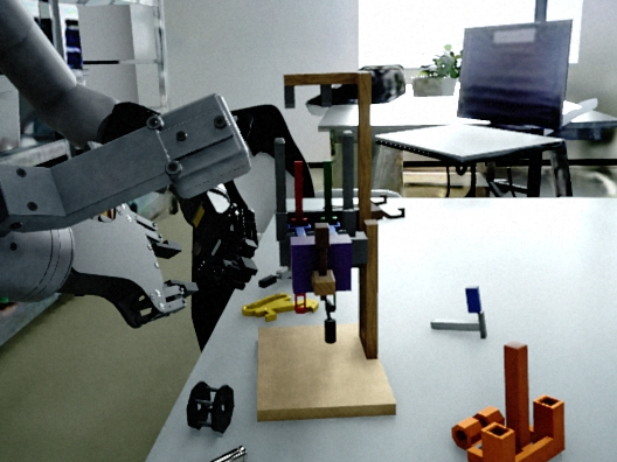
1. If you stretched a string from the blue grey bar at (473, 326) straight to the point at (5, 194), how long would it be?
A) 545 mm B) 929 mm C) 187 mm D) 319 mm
A
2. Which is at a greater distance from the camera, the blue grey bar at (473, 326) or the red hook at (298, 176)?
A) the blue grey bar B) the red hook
A
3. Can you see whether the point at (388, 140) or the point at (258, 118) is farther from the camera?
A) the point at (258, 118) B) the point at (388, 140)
A
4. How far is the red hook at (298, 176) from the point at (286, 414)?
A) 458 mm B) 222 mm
B
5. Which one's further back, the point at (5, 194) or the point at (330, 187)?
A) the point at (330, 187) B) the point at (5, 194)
A
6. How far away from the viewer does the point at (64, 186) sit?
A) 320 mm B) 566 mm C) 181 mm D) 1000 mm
A
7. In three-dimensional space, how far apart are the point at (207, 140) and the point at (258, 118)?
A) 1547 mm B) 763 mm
A
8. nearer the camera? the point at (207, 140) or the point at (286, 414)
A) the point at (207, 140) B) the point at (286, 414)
A
